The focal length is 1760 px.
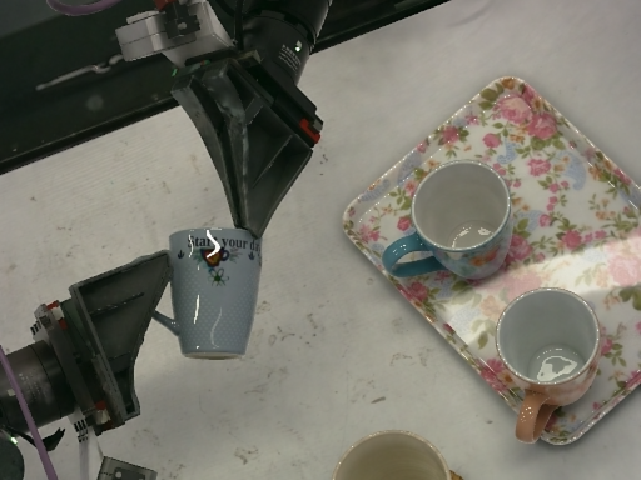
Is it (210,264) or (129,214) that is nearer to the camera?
(210,264)

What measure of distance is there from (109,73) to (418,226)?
1.314ft

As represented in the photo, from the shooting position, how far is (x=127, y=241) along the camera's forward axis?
161.9 cm

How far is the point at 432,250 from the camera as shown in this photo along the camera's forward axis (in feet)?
4.78

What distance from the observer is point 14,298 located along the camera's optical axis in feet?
5.32

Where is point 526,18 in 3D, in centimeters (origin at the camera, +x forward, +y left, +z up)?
(162.3, -19.0, 20.5)

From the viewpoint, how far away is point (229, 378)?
1546 mm

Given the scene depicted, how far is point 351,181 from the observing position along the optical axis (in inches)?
62.81

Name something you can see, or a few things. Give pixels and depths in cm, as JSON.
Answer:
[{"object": "orange cup", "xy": [561, 339], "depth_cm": 147.5}, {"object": "small grey blue cup", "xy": [218, 304], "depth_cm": 125.6}]

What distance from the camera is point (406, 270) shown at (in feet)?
4.92

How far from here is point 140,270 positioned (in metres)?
1.25

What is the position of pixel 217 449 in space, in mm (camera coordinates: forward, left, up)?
(1523, 89, -181)

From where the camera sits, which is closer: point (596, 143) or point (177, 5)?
point (177, 5)

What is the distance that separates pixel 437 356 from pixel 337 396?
9.3 centimetres

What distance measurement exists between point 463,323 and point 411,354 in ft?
0.17

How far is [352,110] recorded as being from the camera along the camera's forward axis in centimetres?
162.3

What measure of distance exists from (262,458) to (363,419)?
0.306 ft

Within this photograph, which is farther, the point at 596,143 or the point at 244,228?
the point at 596,143
